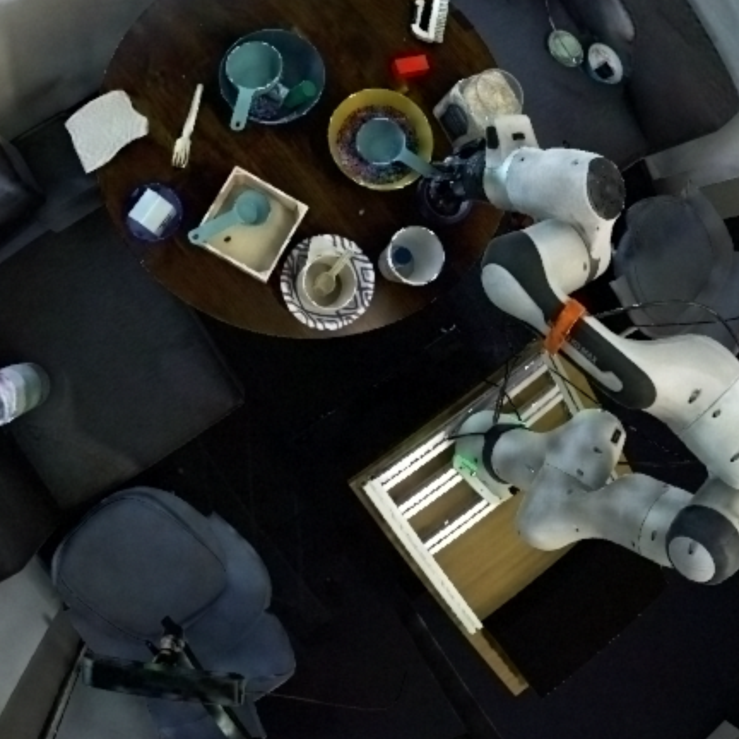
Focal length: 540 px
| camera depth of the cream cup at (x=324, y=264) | 0.9 m. |
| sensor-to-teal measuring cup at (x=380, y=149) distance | 0.8 m. |
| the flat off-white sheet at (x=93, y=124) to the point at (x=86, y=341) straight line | 0.9 m. |
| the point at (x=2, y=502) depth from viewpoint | 1.2 m. |
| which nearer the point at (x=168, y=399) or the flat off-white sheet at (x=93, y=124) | The flat off-white sheet at (x=93, y=124). |
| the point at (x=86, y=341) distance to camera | 1.4 m. |
